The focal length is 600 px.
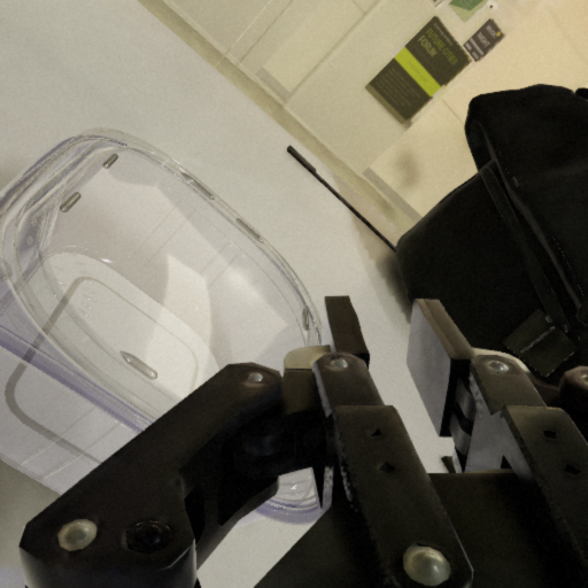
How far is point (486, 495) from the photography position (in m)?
0.096

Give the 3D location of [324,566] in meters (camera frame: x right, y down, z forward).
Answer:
(0.004, 0.037, 0.082)

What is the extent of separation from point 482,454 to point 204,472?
0.054 metres

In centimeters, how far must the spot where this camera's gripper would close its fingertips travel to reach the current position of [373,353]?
36.6

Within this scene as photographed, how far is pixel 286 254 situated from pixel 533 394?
0.426m

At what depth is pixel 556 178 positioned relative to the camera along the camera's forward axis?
63.8cm

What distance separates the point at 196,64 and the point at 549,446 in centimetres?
74.0

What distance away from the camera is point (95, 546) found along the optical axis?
0.262 feet

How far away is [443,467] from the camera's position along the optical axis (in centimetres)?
47.9

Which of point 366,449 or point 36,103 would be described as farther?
point 36,103

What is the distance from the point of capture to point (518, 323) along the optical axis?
62.1 cm

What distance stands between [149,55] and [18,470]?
1.735 feet

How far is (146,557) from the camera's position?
0.078 m

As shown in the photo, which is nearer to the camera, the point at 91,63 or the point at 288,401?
the point at 288,401

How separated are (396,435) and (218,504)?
1.66 inches

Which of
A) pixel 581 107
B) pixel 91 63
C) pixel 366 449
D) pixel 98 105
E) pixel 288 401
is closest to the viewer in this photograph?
pixel 366 449

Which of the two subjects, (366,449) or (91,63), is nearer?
(366,449)

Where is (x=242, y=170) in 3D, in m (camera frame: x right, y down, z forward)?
(-0.051, -0.124, 0.605)

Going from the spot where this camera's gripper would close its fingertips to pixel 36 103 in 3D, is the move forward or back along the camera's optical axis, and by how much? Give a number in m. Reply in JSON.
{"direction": "forward", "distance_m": 0.209}

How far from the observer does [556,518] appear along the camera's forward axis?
83 millimetres

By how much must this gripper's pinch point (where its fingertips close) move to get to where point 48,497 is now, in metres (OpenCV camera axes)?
(-0.109, 0.060, 0.033)

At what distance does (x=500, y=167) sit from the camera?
0.705 metres

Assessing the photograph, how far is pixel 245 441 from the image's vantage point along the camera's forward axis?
12.5cm

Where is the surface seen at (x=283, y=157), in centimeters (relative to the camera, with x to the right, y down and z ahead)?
(-1.4, -17.2, 75.9)

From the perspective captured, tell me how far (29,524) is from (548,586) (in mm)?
70

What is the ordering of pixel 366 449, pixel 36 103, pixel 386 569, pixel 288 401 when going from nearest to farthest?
1. pixel 386 569
2. pixel 366 449
3. pixel 288 401
4. pixel 36 103

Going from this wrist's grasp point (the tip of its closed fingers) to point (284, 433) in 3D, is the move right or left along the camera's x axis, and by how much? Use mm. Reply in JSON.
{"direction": "left", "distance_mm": 26}
